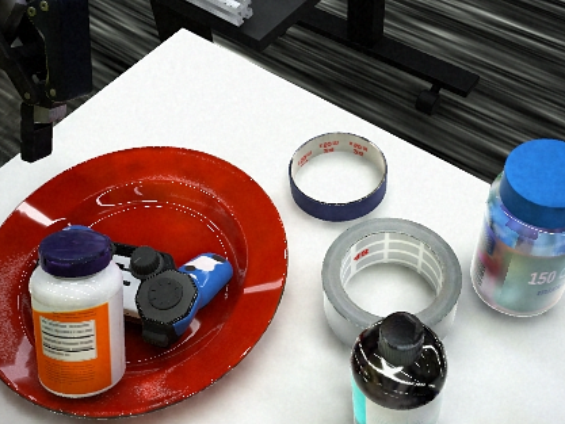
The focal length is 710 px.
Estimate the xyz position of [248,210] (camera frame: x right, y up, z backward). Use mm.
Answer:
(-29, 1, -608)

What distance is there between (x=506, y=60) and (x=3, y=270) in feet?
4.882

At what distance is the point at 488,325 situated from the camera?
1.788 ft

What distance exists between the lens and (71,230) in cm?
50.4

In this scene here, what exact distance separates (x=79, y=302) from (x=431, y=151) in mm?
1255

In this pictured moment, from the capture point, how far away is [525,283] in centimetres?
50.6

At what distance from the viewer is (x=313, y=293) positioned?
57.6 centimetres

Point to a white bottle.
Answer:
[72, 365]

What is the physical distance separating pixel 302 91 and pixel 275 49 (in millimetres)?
1201

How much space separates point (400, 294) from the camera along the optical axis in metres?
0.568

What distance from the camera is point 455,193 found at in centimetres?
62.5

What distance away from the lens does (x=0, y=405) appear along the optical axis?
0.540m

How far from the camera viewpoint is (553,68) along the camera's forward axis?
1.743 metres

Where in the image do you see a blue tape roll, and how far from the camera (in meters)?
(339, 140), 0.653 meters

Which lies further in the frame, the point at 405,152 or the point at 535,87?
the point at 535,87

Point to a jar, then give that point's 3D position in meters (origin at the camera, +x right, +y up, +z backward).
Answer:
(507, 260), at (0.157, -0.034, -0.495)

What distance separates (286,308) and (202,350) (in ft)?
0.252

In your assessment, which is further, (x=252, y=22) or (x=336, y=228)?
(x=252, y=22)

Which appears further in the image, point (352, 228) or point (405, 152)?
point (405, 152)

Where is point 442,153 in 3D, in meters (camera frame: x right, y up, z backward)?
(0.363, 0.132, -1.609)
